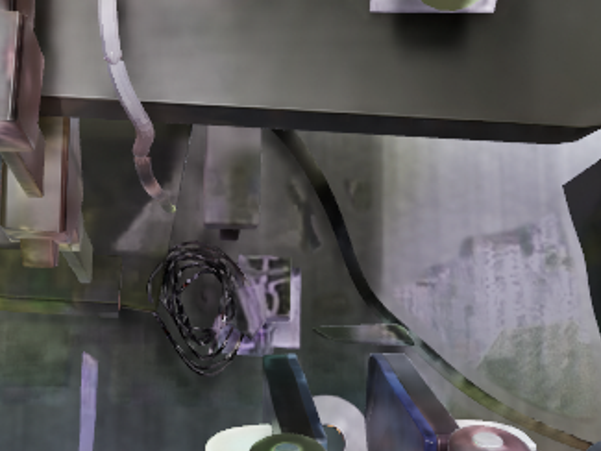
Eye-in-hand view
(1) How far apart are the spot at pixel [418, 333] and the spot at pixel [404, 239] in real space, point to point?
Solution: approx 12.9 centimeters
(2) If I'm looking through this camera, how far away is the spot at pixel [215, 93]?
Solution: It's roughly 25.3 centimeters from the lens.
(3) Does the spot at pixel [398, 178] lie farther from the camera than the spot at pixel [183, 43]? Yes or no?
Solution: yes
(4) Checking: how far is the spot at pixel [418, 333] from my camera right now?
Solution: 111.5 centimeters.
(5) Range to the spot at pixel [518, 413]?
Solution: Estimated at 108.9 centimeters.
(6) What distance is there between the spot at pixel [257, 146] and the spot at pixel [183, 43]?
Solution: 78.9 centimeters or so.
(7) Depth to the spot at pixel [404, 239], please.
Solution: The depth is 114.6 centimeters.
